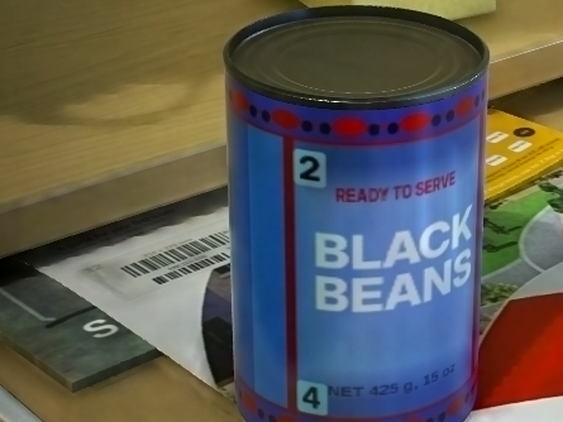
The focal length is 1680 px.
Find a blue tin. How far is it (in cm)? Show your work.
Position in the image: (347, 188)
Opposite edges: (229, 213), (482, 213)
Span in the image = 482 - 229 = 253 px
True span ≈ 7.1 cm
Distance = focal length * true span / span in the image = 1680 * 7.1 / 253 = 47.1 cm
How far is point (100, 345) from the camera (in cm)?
53.6
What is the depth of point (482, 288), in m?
0.58
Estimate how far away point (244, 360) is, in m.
0.49
